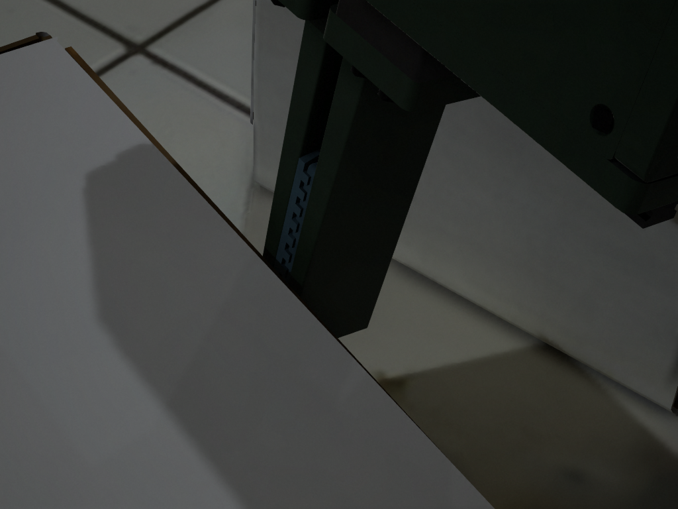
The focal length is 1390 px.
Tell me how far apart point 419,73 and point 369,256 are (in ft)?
0.230

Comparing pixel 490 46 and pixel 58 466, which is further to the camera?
pixel 58 466

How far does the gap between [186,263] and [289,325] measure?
0.026 meters

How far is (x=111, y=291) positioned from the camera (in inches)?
10.65

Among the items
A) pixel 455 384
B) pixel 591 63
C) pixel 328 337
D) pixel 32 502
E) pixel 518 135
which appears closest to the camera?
pixel 591 63

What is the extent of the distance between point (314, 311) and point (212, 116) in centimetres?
28.2

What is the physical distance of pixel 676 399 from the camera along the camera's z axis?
1.529 ft

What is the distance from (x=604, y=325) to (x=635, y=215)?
0.852ft

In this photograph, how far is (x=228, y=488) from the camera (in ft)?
0.783

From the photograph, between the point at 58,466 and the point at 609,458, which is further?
the point at 609,458

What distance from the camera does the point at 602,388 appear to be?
47.3 cm

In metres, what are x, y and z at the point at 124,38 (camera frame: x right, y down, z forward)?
(-0.092, -0.093, 0.596)

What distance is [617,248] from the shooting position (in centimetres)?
43.5

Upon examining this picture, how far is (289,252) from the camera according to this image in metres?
0.285

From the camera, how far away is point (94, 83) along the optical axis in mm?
317

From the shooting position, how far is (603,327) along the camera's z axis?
46.0 centimetres

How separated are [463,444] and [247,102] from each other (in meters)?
0.188

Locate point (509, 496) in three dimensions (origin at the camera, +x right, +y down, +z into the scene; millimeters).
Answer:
(54, 77, 439)

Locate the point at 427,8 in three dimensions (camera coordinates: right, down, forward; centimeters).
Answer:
(1.4, -3.9, 21.9)

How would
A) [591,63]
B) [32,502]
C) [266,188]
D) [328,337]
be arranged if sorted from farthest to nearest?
[266,188] → [328,337] → [32,502] → [591,63]

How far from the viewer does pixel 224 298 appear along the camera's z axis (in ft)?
0.890

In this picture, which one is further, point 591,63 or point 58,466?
point 58,466
